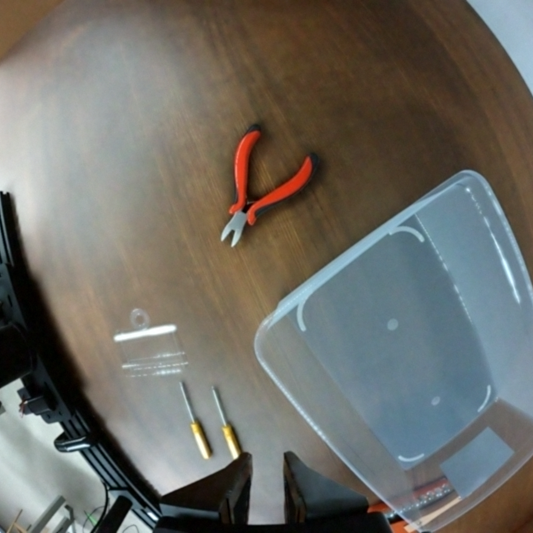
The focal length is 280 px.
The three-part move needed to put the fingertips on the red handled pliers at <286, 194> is 1.5 cm right, 17.2 cm up and 9.3 cm forward.
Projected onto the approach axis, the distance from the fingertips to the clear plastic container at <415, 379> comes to 11.6 cm.
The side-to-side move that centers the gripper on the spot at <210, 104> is 5.9 cm left.
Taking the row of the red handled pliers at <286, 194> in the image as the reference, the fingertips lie below it.
